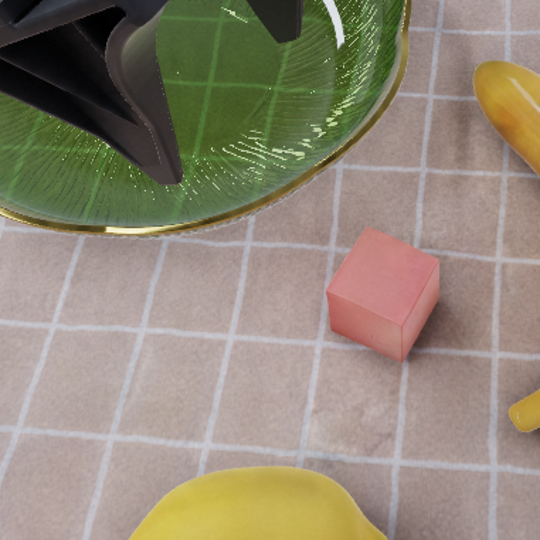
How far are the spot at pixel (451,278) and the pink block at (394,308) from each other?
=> 5.3 cm
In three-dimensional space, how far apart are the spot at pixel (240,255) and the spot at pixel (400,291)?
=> 8.8 cm
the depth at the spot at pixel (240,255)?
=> 42.6 cm
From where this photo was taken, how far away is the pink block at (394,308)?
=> 36.4 cm
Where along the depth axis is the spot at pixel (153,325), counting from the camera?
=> 41.3 cm
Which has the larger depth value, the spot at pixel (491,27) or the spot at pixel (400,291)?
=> the spot at pixel (491,27)
